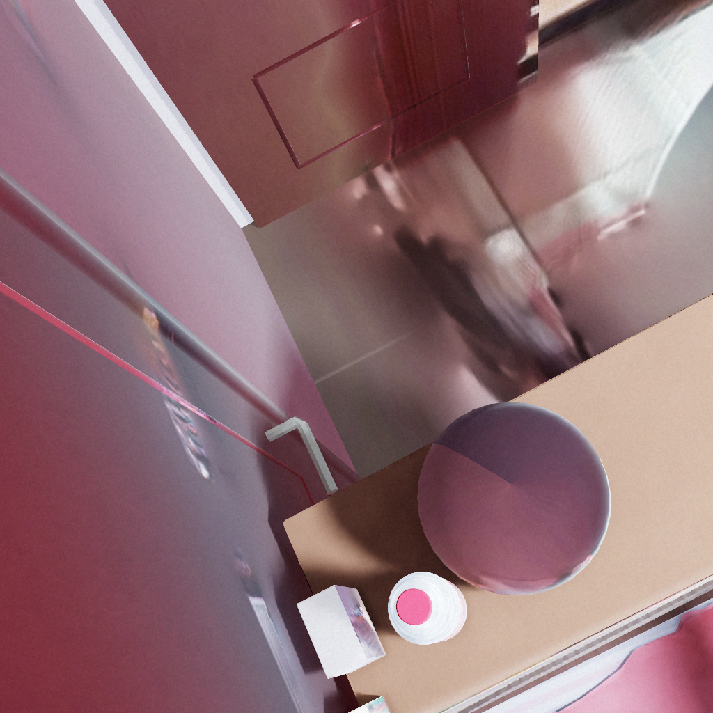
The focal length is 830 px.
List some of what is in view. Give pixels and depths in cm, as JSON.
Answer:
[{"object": "small rectangular box", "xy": [334, 614], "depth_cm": 80.1}]

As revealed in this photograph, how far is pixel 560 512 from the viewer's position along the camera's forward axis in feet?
2.468

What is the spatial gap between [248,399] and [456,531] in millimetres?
521

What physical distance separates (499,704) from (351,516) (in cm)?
55.7

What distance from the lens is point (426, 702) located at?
0.865 metres

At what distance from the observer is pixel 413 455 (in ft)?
3.104

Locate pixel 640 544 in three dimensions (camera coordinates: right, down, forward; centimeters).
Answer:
(29.9, 19.8, 87.0)

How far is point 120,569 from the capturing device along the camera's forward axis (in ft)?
1.758

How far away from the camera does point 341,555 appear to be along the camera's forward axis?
0.928 m

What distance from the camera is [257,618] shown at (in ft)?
2.484

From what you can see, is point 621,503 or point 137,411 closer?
point 137,411

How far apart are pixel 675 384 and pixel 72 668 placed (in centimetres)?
71.0

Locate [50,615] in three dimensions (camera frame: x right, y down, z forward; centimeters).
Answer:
(-15.9, 13.5, 43.0)

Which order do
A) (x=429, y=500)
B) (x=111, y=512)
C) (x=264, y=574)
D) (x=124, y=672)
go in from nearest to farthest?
(x=124, y=672) < (x=111, y=512) < (x=429, y=500) < (x=264, y=574)

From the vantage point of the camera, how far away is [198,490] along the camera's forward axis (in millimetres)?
780

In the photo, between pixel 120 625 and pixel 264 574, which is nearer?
pixel 120 625

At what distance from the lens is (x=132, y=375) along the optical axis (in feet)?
2.497

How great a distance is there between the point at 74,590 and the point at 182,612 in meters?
0.147
